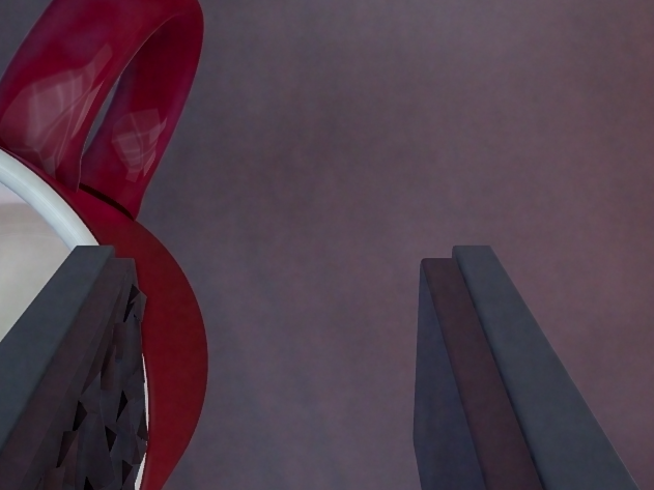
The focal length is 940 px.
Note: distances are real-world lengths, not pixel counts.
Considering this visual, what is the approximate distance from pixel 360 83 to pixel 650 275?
0.12m

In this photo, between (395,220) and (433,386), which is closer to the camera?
(433,386)

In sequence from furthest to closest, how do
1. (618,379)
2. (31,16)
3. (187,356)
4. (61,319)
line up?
(618,379), (31,16), (187,356), (61,319)

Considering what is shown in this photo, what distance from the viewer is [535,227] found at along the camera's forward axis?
32.5 cm

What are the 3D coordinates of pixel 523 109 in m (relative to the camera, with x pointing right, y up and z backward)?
(0.066, 0.046, -0.318)

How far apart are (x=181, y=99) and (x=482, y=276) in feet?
0.41

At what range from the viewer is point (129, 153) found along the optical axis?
19.5cm

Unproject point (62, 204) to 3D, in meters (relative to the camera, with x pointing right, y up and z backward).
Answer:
(-0.034, 0.005, -0.121)

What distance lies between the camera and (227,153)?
31.9 cm

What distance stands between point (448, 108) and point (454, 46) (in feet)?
0.07

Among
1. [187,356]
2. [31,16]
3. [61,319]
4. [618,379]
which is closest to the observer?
[61,319]

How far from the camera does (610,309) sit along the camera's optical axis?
0.33 meters

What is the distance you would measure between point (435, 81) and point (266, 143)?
0.06 meters

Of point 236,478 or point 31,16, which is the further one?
point 236,478

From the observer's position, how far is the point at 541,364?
6.4cm

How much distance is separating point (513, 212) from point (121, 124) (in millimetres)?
168

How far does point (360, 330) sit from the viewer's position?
33.1 cm

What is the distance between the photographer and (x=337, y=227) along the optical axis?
12.76 inches

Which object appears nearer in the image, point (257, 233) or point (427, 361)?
point (427, 361)

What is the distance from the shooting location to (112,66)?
137 millimetres

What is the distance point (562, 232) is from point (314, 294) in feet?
0.29

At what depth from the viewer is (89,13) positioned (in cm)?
13.9

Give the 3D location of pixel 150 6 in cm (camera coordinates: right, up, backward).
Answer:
(-2.7, 3.7, -14.5)
